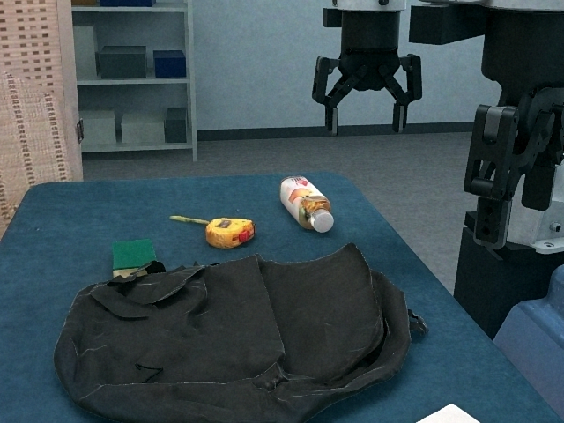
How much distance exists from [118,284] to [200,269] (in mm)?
125

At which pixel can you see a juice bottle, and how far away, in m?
[298,204], 1.147 m

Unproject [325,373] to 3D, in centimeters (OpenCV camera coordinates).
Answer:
(5.1, 19.0, 72.9)

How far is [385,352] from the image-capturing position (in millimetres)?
760

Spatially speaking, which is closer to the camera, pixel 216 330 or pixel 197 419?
pixel 197 419

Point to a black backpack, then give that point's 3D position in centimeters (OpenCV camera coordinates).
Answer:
(130,352), at (-18.4, 17.1, 75.6)

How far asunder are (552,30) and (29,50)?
116.4 centimetres

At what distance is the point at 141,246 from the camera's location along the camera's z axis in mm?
1020

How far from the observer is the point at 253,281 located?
0.882 m

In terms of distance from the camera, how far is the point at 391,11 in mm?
783

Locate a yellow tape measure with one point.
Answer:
(231, 228)

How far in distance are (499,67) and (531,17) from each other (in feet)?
0.124

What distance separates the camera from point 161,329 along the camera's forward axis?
79.9 centimetres

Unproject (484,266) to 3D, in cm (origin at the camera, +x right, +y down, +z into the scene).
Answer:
(36.1, 9.8, 110.9)

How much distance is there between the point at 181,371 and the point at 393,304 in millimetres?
286

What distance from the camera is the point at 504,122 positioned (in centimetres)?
39.2

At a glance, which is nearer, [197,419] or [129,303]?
[197,419]

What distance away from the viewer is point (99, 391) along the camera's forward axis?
2.190 feet

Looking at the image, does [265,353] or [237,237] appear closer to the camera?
[265,353]

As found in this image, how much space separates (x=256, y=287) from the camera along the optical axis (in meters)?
0.870
